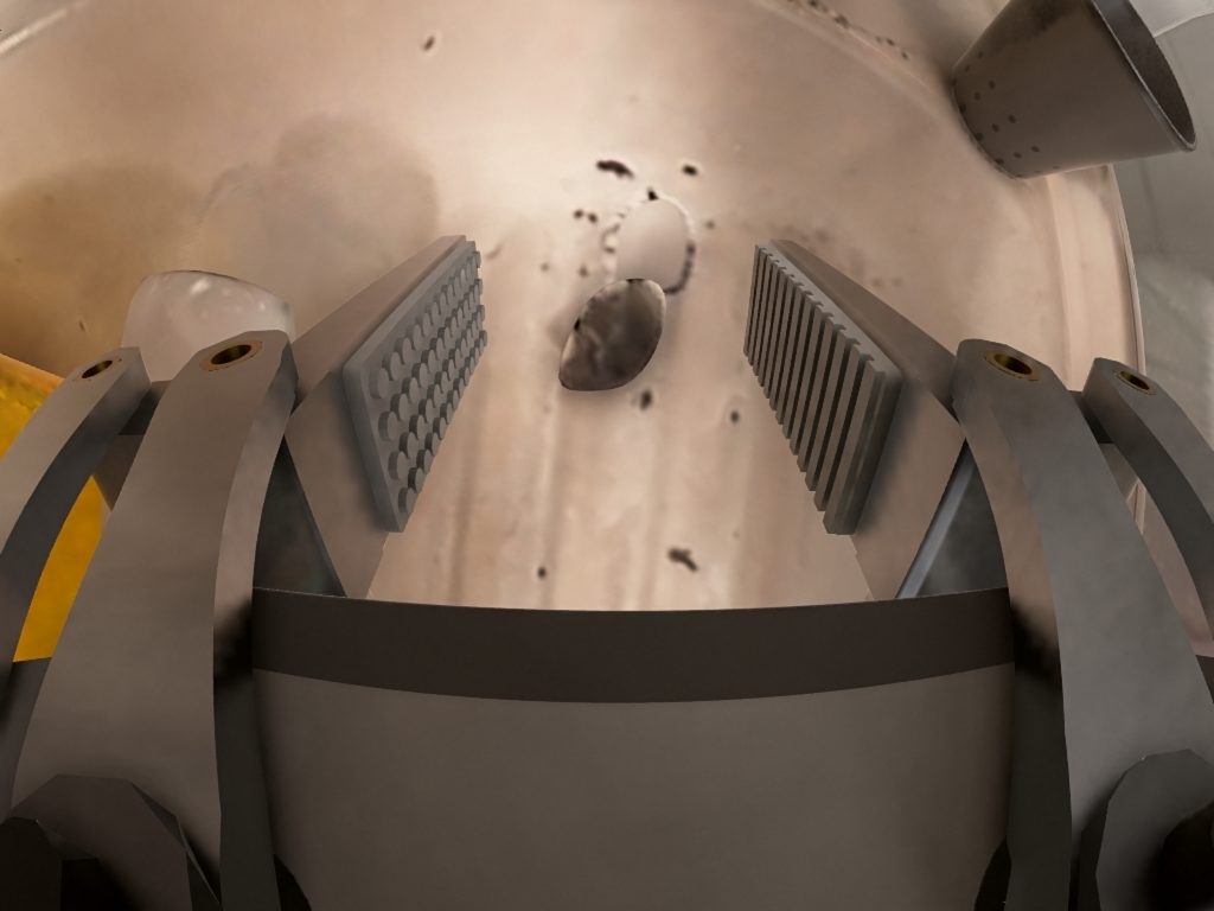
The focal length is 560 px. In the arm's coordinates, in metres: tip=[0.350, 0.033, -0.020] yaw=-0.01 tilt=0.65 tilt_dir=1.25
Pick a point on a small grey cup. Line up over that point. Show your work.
Small grey cup: pixel (1085, 104)
Where the gripper would land: (572, 343)
Error right in the image ≈ 0.104 m
Error up in the image ≈ 0.054 m
Image right, in the arm's axes = (cos(yaw), sin(yaw)) = (cos(-0.01), sin(-0.01)) = (1.000, -0.010)
Image up, in the arm's axes = (-sin(yaw), cos(yaw)) = (0.010, 1.000)
Move = error right × image right + error up × image up = 0.104 × (1.000, -0.010) + 0.054 × (0.010, 1.000) = (0.105, 0.053) m
New position = tip + move = (0.350, 0.033) + (0.105, 0.053) = (0.455, 0.086) m
Length of the move = √(0.105² + 0.053²) = 0.118 m
Lined up before moving (within 0.02 m)? 0.118 ≥ 0.02, so no
